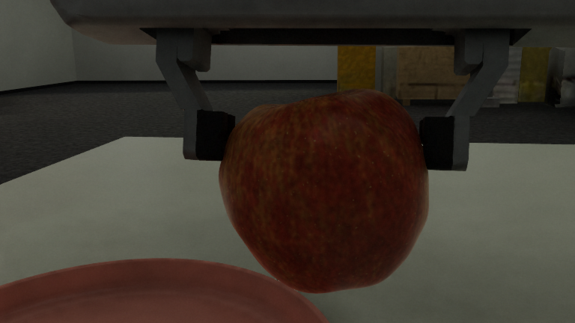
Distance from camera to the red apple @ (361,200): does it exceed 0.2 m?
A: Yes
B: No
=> B
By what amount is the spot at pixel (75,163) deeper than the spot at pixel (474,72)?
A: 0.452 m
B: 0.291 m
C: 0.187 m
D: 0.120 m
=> A
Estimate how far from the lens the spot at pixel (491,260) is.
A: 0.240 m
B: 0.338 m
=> B
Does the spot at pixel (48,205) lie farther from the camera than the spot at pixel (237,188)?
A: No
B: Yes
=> B
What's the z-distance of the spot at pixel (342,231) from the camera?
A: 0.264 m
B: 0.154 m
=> B
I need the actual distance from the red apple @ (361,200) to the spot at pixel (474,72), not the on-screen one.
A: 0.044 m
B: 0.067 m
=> B
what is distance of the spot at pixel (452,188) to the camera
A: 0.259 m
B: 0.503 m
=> B
